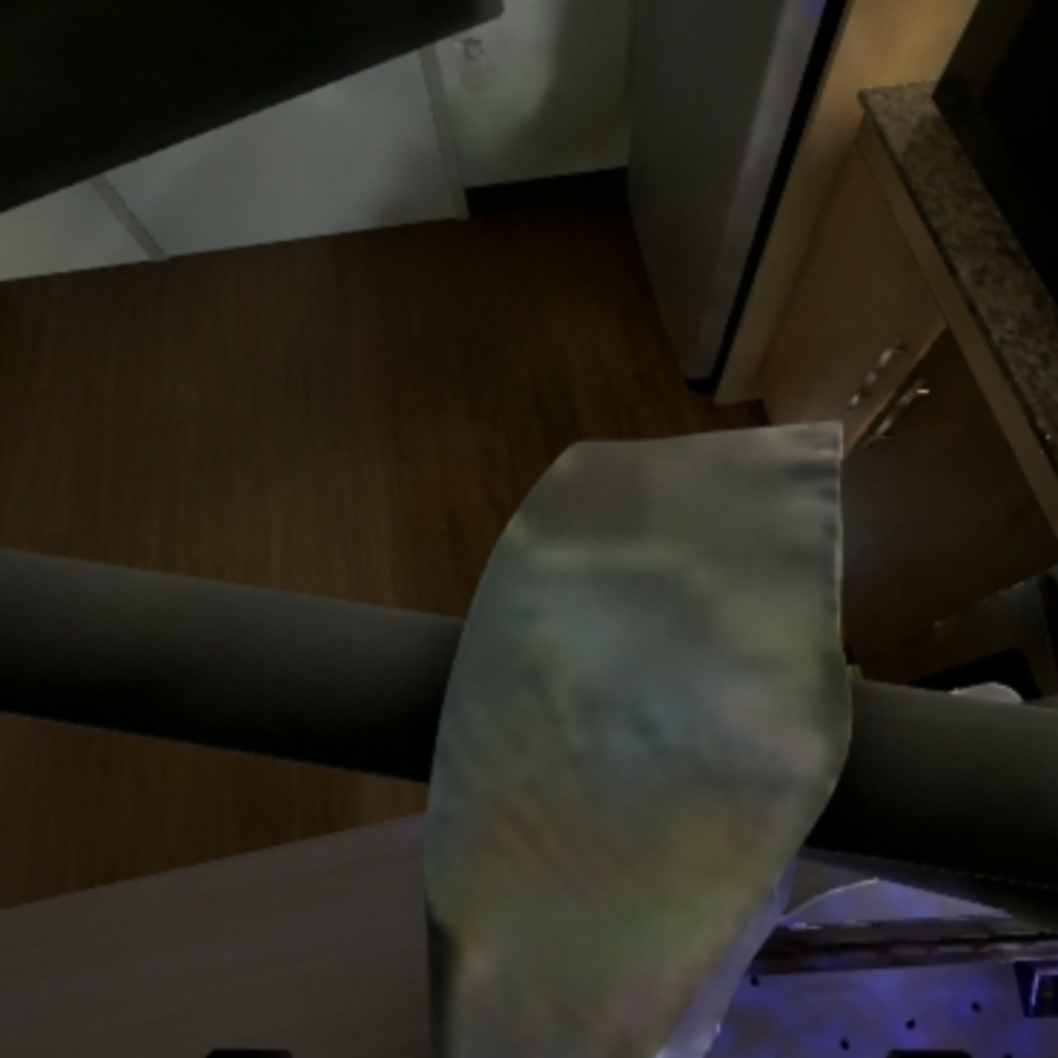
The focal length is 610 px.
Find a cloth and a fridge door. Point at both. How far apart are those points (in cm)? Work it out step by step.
Cloth: at (637, 683), depth ≈ 5.8 cm
Fridge door: at (706, 147), depth ≈ 122.5 cm
Offset in the image plane ≈ 88.2 cm
Depth offset = 122.5 - 5.8 = 116.7 cm
Distance = sqrt(offset in the image plane^2 + depth offset^2) = sqrt(88.2^2 + 116.7^2) = 146.3 cm
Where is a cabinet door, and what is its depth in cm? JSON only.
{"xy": [852, 365], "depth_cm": 119.9}
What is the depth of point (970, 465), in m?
0.937
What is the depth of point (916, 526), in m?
1.097
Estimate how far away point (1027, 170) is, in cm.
81.8
